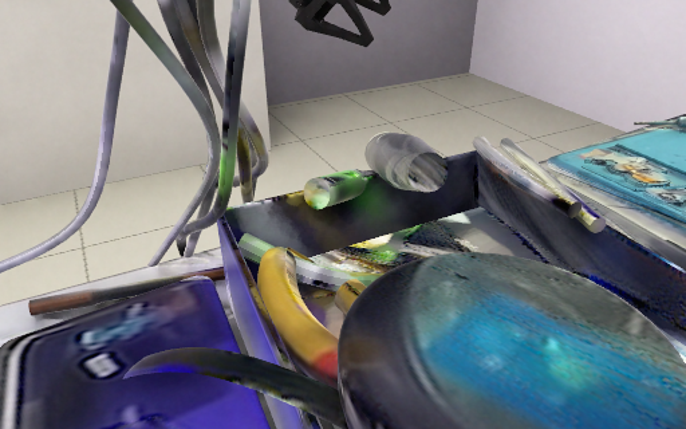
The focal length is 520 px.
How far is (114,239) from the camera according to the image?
1622mm

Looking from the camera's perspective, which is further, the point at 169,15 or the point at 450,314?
the point at 169,15

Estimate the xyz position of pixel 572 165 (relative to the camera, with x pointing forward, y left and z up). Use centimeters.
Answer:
(28.9, -12.8, 2.7)

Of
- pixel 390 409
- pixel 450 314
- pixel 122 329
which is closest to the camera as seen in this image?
pixel 390 409

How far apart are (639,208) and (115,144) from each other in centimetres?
192.2

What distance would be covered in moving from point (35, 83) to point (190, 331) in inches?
73.42

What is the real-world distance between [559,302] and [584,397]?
2.5 cm

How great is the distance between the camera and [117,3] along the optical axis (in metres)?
0.102

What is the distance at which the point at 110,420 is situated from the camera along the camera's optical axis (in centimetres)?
13.2

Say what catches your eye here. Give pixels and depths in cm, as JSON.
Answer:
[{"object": "green cylinder", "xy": [323, 185], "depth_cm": 18.0}, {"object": "grey cylinder", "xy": [416, 160], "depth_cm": 15.2}]

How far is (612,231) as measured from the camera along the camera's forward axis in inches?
6.60

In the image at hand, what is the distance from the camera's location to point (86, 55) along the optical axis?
1.722 metres

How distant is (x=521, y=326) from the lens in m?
0.102

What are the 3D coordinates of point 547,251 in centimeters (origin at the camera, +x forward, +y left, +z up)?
(19.5, -7.7, -1.4)

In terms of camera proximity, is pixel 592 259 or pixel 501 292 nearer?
pixel 501 292

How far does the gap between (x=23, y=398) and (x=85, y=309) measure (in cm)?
5.9

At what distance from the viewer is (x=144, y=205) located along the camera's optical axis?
1802mm

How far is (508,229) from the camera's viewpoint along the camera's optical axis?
0.683 feet
